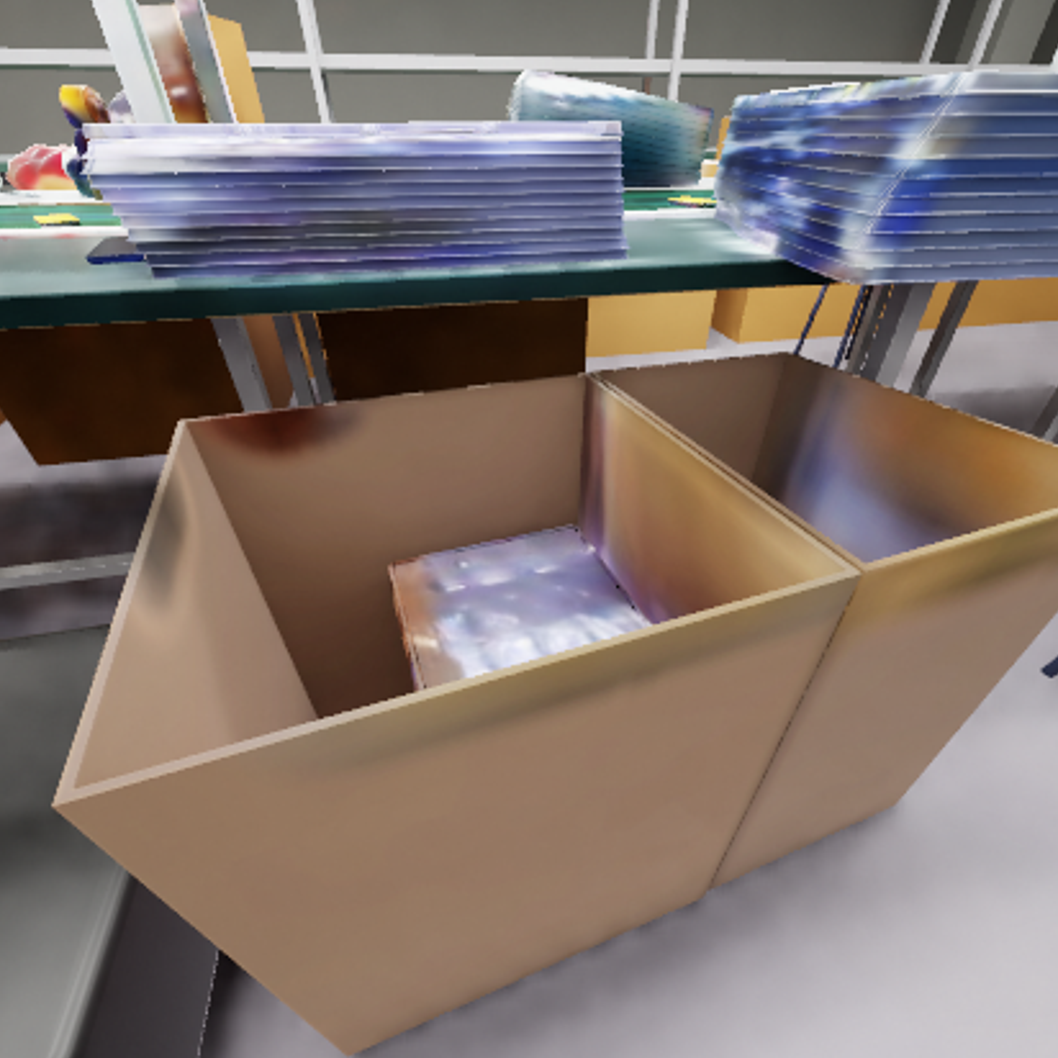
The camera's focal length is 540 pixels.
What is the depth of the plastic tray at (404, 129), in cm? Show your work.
Actual size ≈ 51.9 cm
Edges: (82, 130), (621, 130)
Size in pixels = 621 − 82 = 539 px
Depth = focal length × actual size / size in pixels = 540 × 51.9 / 539 = 52.0 cm
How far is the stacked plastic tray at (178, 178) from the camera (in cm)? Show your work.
Actual size ≈ 52.8 cm
Edges: (89, 181), (620, 173)
Size in pixels = √((620 − 89)² + (181 − 173)²) = 531 px
Depth = focal length × actual size / size in pixels = 540 × 52.8 / 531 = 53.7 cm
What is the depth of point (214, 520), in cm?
63.7
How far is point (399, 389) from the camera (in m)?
1.924
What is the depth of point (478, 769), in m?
0.382
